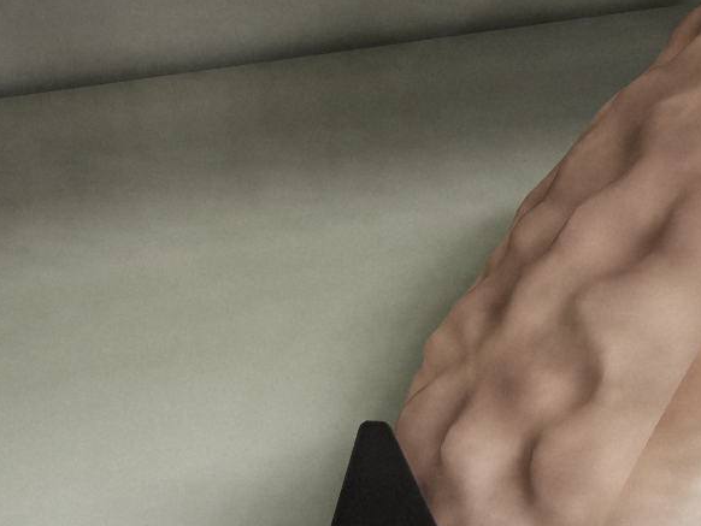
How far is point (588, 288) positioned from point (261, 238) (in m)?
0.179

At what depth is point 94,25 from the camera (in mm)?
290

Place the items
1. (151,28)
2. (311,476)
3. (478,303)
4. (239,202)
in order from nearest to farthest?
(478,303) → (311,476) → (239,202) → (151,28)

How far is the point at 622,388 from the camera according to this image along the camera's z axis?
8.1 cm

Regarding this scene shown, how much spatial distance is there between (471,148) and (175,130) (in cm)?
11.8

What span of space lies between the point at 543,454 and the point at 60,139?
0.839ft

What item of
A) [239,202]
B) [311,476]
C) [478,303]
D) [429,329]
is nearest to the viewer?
[478,303]

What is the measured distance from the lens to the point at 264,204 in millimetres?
266

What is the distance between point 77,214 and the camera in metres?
0.264

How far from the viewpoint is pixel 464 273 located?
24.6cm

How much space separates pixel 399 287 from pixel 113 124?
138 mm

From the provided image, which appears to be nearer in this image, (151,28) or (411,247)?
(411,247)

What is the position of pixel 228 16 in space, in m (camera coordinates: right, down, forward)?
(-0.050, -0.101, 0.298)

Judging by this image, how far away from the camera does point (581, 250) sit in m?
0.092

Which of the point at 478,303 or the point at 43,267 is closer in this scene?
the point at 478,303

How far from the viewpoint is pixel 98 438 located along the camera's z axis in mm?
212

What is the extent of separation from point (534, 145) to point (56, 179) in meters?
0.184

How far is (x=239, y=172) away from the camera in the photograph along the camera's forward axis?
27.6 centimetres

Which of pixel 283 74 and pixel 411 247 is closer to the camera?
pixel 411 247

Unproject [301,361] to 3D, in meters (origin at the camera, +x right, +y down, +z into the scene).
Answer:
(-0.015, 0.031, 0.227)

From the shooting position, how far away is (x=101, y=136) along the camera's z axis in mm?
288

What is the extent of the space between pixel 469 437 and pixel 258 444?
12.4 centimetres

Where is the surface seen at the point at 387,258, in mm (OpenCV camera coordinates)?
(13, -2, 251)
